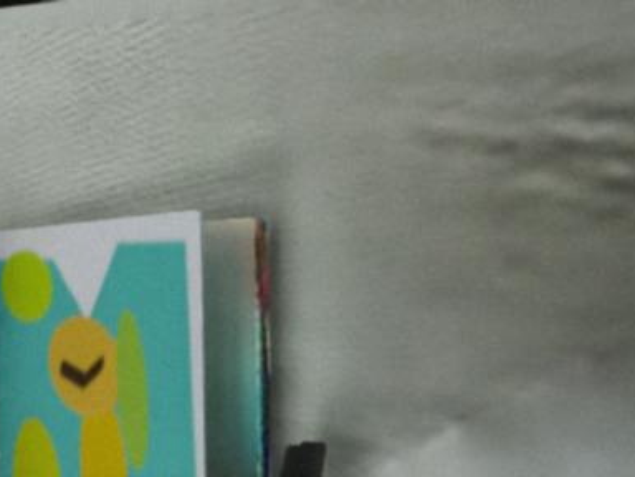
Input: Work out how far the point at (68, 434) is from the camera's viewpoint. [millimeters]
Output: 181 mm
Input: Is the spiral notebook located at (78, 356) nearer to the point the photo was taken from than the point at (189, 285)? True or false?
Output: false
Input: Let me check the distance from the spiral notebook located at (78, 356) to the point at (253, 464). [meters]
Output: 0.066 m
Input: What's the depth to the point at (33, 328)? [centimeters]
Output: 19.2 cm
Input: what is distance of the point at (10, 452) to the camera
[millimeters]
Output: 208 mm
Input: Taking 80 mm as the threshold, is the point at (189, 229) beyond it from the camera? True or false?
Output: true
